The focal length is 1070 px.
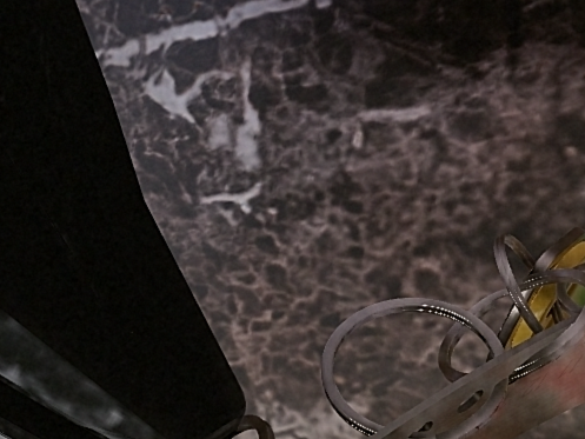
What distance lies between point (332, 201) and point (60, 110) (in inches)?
4.93

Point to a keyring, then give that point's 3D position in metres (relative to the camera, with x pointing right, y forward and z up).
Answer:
(465, 431), at (0.020, 0.126, -0.025)

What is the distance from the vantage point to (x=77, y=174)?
135 millimetres

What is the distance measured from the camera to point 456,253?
0.24 metres

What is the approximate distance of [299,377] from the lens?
25.8 centimetres

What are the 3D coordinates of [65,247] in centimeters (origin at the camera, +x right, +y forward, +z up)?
(-2.9, 13.5, -0.4)

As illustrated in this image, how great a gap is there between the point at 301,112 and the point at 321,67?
0.039 ft

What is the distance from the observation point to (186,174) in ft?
0.92

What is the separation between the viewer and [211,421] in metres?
0.12

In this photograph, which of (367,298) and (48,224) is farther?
(367,298)

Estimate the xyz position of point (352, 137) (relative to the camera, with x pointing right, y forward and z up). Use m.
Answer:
(0.014, 0.256, 0.020)

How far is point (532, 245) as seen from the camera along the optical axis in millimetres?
231

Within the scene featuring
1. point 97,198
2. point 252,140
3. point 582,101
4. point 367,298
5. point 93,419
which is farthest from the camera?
point 252,140

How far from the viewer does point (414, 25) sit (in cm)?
25.0

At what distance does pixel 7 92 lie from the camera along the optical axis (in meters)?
0.15

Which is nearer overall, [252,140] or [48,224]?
[48,224]

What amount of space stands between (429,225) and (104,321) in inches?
5.43

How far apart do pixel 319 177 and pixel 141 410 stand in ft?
0.51
